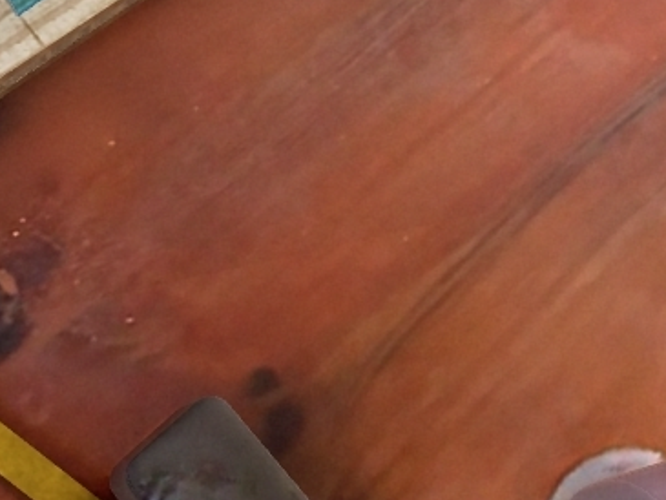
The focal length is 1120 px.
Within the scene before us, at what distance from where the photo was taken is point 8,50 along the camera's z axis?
35.7cm

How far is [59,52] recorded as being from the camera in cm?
38.0

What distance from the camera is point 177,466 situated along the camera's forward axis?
327 millimetres

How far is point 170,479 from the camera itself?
1.068ft

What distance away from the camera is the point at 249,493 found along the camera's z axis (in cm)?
33.3

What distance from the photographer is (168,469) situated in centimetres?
32.6
